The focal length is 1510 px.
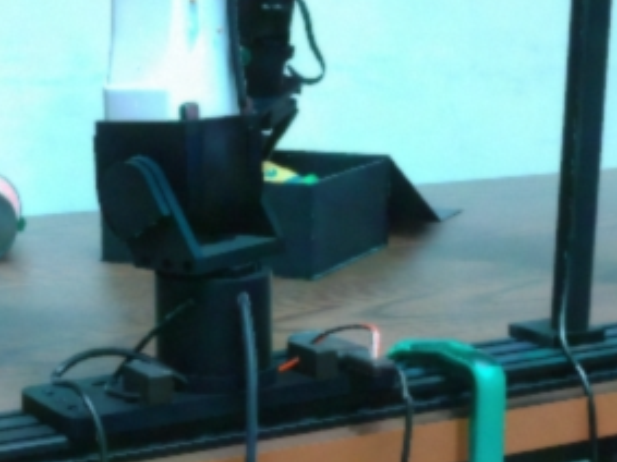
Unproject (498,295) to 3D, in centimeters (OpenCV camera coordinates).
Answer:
(14.6, 5.0, 118.0)

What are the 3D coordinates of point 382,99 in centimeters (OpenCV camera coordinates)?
(8.8, -15.7, 182.3)

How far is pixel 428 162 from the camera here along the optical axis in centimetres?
187.3

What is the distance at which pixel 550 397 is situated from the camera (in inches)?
34.99

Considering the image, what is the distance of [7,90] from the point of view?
5.134 feet

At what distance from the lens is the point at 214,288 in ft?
2.51

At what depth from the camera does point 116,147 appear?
0.78m

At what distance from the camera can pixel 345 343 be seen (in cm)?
82.9

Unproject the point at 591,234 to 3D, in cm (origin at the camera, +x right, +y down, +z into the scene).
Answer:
(17.0, 0.2, 92.6)

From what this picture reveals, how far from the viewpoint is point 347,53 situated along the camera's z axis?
178.7 centimetres

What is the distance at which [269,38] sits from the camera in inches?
51.05

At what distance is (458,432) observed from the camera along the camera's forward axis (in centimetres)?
84.3
